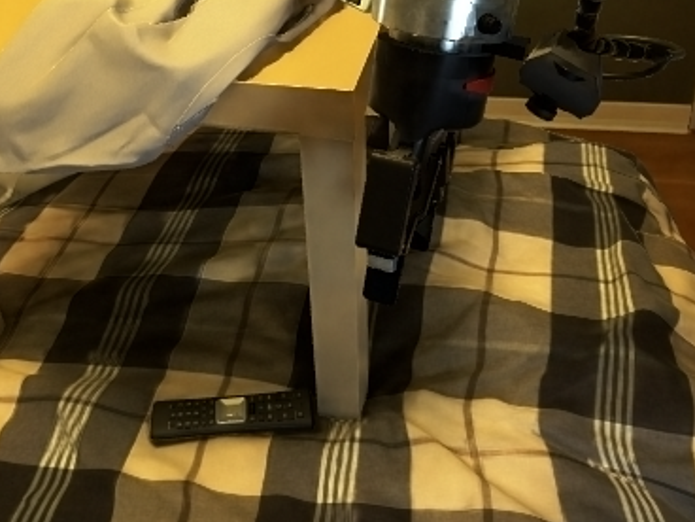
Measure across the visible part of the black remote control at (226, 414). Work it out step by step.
True span: about 18.3 cm
Edge pixels: (151, 419), (313, 409)
Span in pixels = sqrt((313 - 151)^2 + (419 - 409)^2) = 162 px
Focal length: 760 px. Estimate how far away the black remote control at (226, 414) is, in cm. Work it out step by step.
Distance from the camera = focal length * true span / span in pixels = 760 * 18.3 / 162 = 85.9 cm
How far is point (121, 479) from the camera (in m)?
0.794
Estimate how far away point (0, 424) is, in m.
0.871
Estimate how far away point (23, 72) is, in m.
0.690
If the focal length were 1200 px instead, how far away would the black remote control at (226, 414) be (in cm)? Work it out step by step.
Distance from the camera = focal length * true span / span in pixels = 1200 * 18.3 / 162 = 135.6 cm
